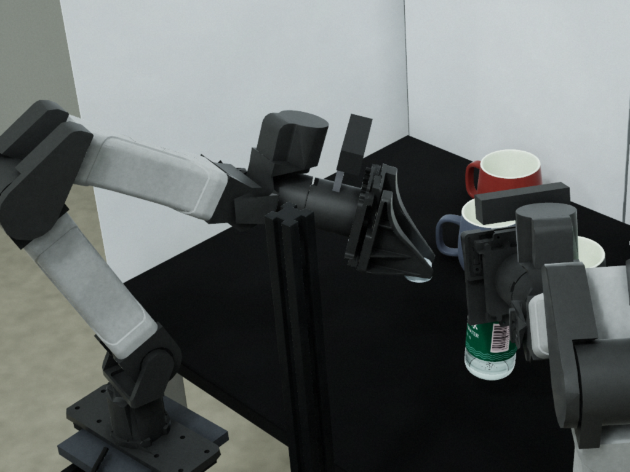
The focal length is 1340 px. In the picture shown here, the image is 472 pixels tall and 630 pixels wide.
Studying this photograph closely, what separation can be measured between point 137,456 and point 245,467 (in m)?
1.12

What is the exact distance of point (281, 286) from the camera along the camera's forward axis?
115.6cm

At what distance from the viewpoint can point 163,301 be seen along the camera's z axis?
1.77 metres

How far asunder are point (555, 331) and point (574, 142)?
3.070 ft

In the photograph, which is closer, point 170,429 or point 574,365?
point 574,365

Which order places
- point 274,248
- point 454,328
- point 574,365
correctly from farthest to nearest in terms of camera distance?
point 454,328 > point 274,248 > point 574,365

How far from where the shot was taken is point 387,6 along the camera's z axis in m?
1.99

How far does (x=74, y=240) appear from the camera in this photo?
4.464 ft

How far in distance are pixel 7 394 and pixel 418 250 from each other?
1548 millimetres

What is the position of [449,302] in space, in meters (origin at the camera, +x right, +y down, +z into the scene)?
(0.172, 0.085, 1.719)

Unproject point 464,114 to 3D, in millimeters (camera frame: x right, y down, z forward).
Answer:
(223, -181, 2006)

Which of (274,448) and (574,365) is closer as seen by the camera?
(574,365)

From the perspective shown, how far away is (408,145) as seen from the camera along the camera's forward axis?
2.09 m

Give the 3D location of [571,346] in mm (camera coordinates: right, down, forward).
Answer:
(183, 79, 955)

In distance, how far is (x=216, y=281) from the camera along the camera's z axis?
1799mm

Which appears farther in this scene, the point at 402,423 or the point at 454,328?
the point at 454,328

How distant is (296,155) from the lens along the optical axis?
147.5 centimetres

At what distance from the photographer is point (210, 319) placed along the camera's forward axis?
172.4 cm

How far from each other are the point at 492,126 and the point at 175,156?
70.3 centimetres

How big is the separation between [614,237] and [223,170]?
627 mm

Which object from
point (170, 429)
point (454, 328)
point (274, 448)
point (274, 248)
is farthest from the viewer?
point (274, 448)

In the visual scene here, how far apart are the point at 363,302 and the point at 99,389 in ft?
1.17

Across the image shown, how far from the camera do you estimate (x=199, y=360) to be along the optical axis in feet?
5.42
